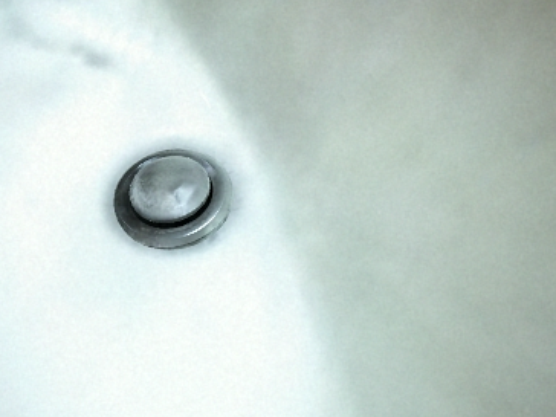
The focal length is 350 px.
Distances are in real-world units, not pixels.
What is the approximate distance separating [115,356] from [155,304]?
0.077 feet

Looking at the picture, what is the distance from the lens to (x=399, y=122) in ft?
0.290

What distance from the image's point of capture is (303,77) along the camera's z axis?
13.4 centimetres

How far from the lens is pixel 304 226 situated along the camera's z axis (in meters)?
0.122

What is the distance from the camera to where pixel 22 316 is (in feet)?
0.307

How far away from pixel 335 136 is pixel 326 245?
0.122ft

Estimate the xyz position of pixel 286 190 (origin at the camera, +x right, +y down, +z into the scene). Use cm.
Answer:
(0.3, -0.7, 13.7)

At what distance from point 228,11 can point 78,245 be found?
13.7 cm

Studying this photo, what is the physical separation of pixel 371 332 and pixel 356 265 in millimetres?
21

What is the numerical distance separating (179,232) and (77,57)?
0.463ft

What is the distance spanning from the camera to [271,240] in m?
0.130

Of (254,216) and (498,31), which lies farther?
(254,216)

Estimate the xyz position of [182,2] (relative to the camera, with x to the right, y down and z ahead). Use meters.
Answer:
(-0.058, -0.124, 0.179)

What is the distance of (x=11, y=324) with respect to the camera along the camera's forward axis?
90mm

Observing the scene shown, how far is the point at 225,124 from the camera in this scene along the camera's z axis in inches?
6.63

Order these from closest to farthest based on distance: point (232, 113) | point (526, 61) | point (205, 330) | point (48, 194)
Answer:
1. point (526, 61)
2. point (205, 330)
3. point (48, 194)
4. point (232, 113)

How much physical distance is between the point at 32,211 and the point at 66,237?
0.022 m

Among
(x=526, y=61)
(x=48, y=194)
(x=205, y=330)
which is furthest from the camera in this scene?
(x=48, y=194)

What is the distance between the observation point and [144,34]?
0.615 feet

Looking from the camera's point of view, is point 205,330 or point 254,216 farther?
point 254,216

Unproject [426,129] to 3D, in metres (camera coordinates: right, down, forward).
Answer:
(0.036, -0.019, 0.078)

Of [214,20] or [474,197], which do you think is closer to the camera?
[474,197]

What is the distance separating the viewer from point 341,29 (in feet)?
0.363
